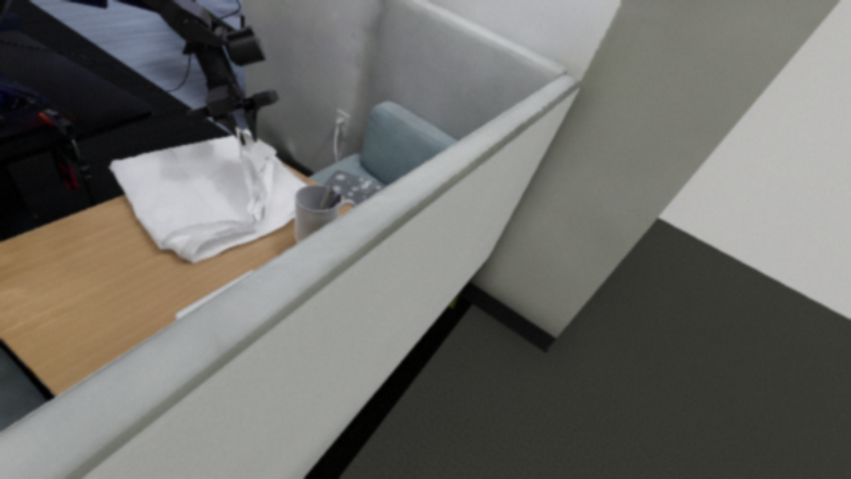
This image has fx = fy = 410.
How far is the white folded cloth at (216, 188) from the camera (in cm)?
91.9
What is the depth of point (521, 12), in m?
1.225
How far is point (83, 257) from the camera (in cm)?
74.9
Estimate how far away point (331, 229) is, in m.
0.489
